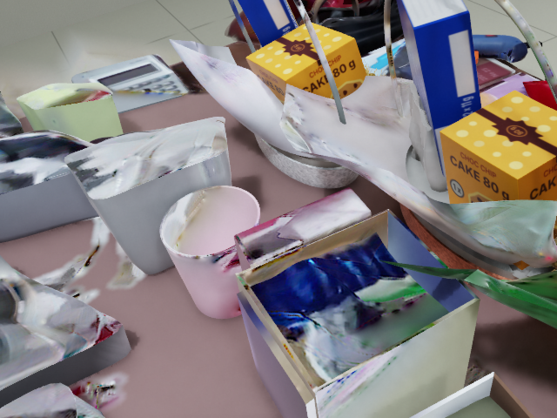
Operator: Looking at this photo, what's the depth of the spot at pixel (470, 89)?
A. 10 inches
B. 19 inches
Robot: B. 19 inches
Operator: The spot at pixel (104, 159) and the pink box at (335, 212): distance?
A. 9 inches
B. 16 inches
Robot: A. 9 inches
Operator: Can you tell how far the pink box at (335, 212) is from the camera?
A. 5 inches
B. 17 inches
C. 11 inches
D. 7 inches
Robot: B. 17 inches
